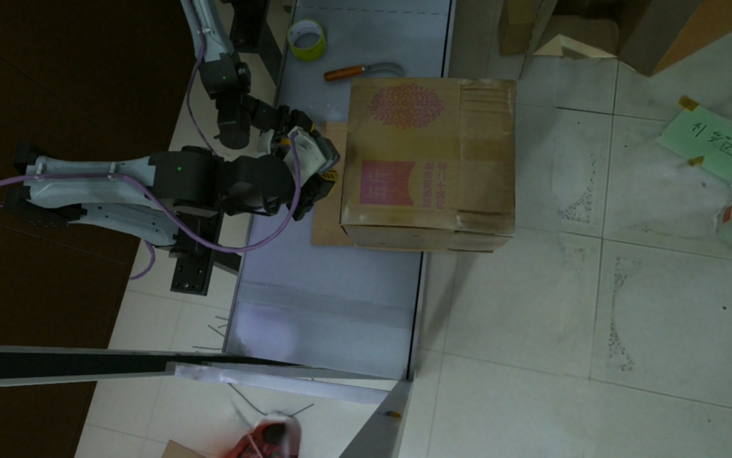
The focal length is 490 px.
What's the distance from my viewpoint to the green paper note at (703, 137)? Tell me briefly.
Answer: About 183 centimeters from the camera.
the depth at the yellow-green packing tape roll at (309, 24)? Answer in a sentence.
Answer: The depth is 117 centimeters.
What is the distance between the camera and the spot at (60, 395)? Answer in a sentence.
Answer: The depth is 163 centimeters.
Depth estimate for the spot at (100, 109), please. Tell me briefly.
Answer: Approximately 160 centimeters.
